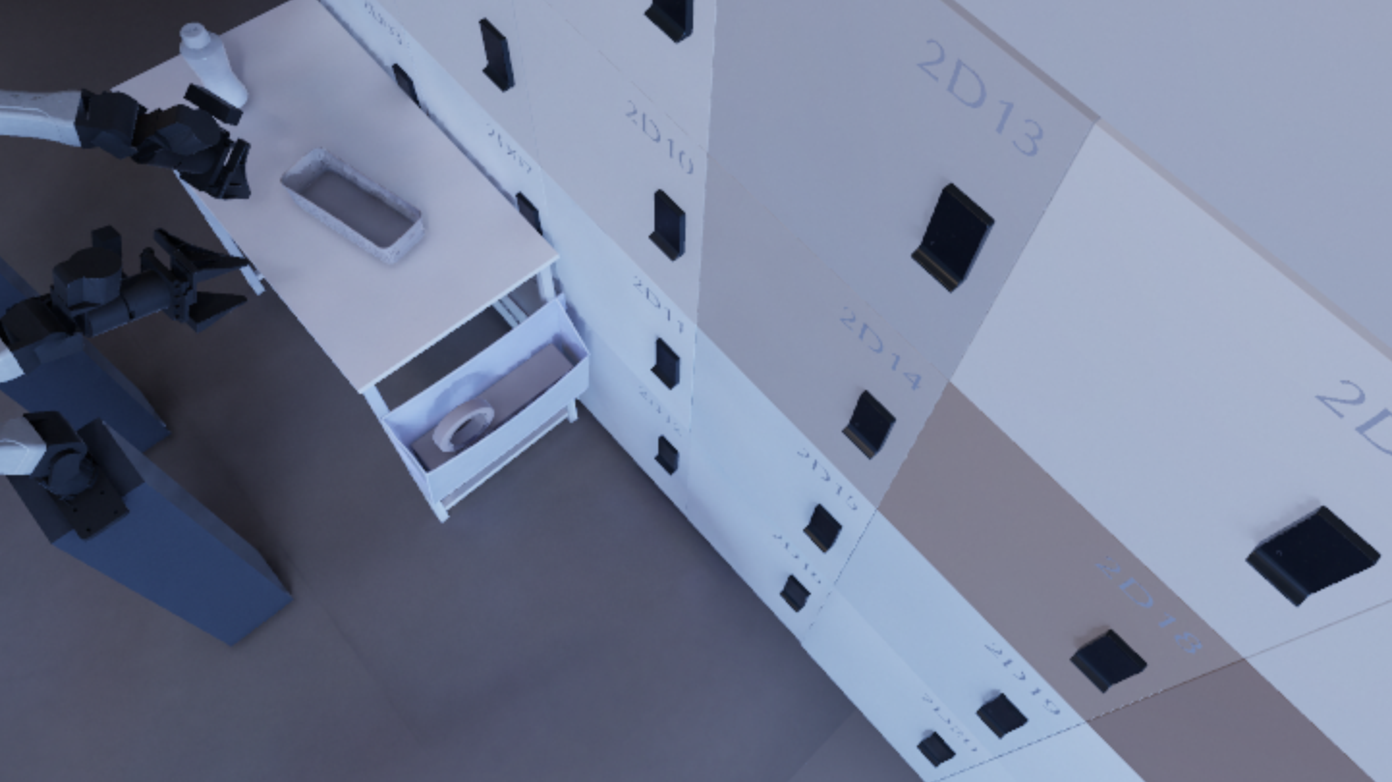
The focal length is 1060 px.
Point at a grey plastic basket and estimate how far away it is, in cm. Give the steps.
Pixel: (365, 226)
Edges: (293, 166), (414, 244)
Span in the image = √((414 - 293)² + (244 - 166)²) = 144 px
Real span ≈ 25.3 cm
Depth = focal length · real span / span in the image = 1060 · 25.3 / 144 = 186.2 cm
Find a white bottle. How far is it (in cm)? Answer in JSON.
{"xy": [217, 58], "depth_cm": 184.1}
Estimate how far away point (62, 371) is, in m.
2.025
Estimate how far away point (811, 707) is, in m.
2.260
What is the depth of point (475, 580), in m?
2.311
